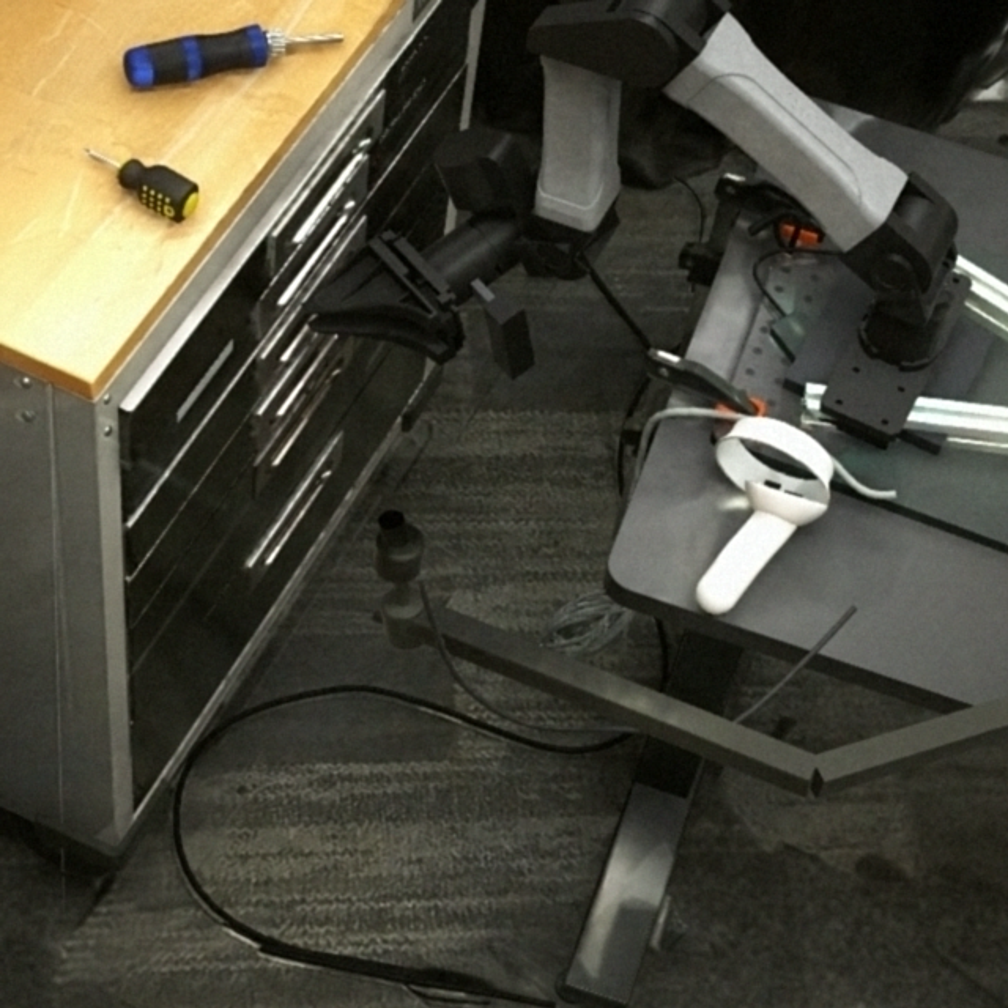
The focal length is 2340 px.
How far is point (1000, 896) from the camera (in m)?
2.586
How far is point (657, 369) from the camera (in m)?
1.900
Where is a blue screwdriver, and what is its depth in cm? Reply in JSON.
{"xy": [208, 54], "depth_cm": 186.0}
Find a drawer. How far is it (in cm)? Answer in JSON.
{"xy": [136, 430], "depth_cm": 178.1}
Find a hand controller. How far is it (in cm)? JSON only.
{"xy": [737, 559], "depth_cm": 179.7}
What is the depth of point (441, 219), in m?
2.405
